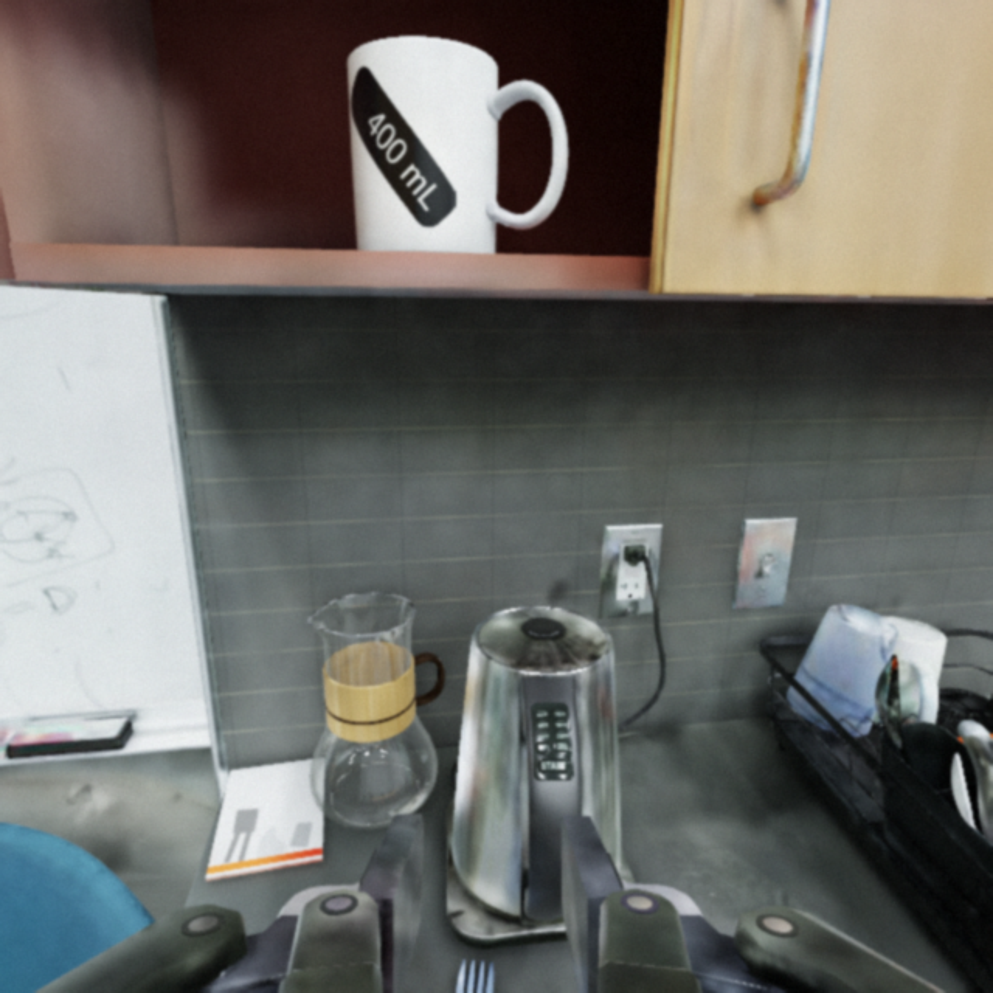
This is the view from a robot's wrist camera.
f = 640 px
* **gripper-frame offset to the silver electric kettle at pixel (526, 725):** 2 cm to the right, 4 cm down and 32 cm forward
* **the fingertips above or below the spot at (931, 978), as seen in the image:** above
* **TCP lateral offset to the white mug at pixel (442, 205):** 3 cm to the left
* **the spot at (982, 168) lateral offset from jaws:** 27 cm to the right
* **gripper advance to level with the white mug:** 18 cm
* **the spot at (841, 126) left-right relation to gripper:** right
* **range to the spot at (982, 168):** 36 cm
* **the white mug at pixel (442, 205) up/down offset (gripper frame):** 26 cm up
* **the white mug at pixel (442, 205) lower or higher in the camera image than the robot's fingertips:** higher
